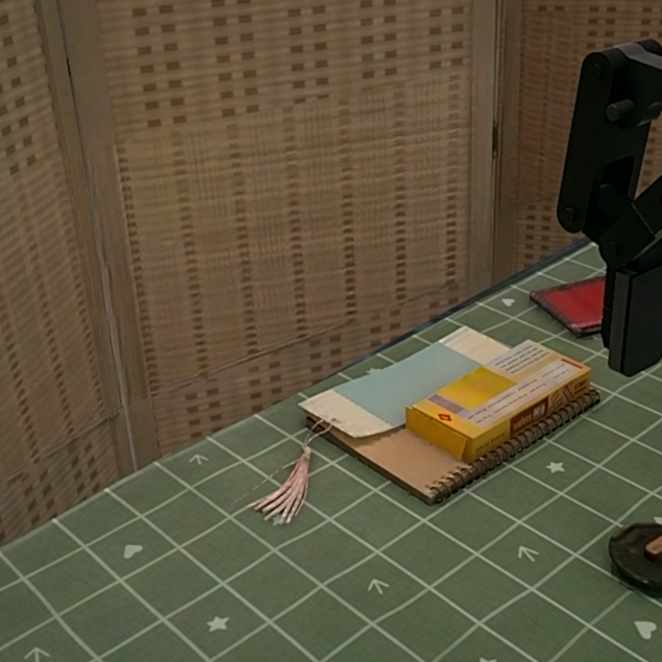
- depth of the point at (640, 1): 141.7 cm
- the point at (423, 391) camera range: 86.9 cm
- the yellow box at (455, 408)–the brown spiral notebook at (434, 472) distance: 6.0 cm
